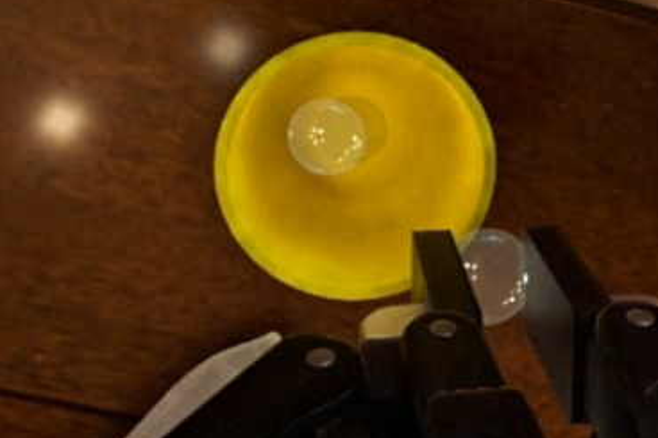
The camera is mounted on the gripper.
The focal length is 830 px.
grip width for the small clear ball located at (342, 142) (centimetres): 2
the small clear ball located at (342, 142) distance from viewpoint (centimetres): 20
